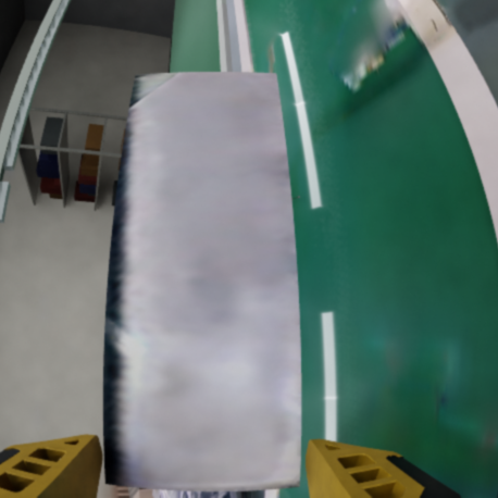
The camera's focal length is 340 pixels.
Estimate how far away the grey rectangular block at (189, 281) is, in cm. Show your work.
Real size ≈ 7.8 cm
Edges: (107, 281), (297, 281)
Size in the image = 297 - 107 = 190 px
Distance from the camera = focal length * real size / size in the image = 340 * 7.8 / 190 = 14.0 cm
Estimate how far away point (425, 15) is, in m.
0.253
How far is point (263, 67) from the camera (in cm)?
62.2
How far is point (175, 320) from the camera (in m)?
0.131
